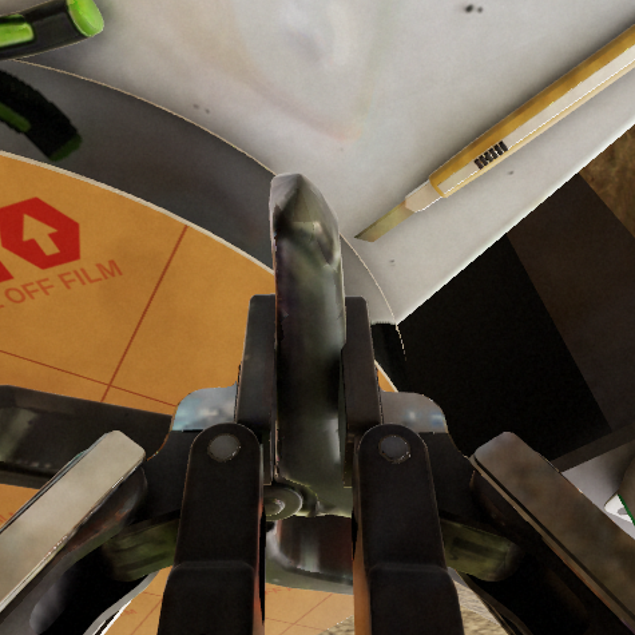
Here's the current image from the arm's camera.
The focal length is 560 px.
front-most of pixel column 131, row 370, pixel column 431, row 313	Pixel column 131, row 370
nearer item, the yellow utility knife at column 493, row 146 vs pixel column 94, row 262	Pixel column 94, row 262
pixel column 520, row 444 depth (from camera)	4 inches
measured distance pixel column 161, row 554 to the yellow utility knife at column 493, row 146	9 inches
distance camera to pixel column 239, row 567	3 inches
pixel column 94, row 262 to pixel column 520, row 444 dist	6 inches
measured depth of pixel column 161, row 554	4 inches
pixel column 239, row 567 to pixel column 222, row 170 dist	7 inches
